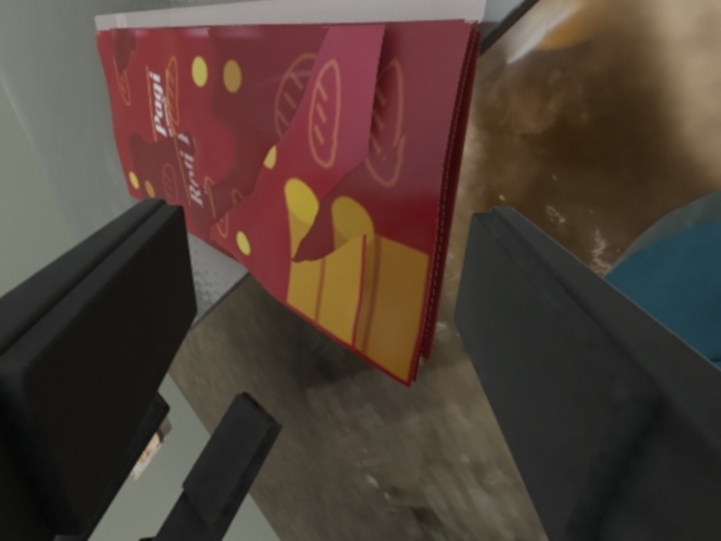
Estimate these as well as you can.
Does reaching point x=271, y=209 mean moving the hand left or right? left
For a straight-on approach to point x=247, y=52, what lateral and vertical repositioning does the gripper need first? left 3.1 cm / up 3.4 cm
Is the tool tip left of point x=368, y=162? yes
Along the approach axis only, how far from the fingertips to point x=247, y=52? 10.1 cm
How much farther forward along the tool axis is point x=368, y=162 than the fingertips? 5.6 cm
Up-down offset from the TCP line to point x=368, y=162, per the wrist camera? up 0.4 cm
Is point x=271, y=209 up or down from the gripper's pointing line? down
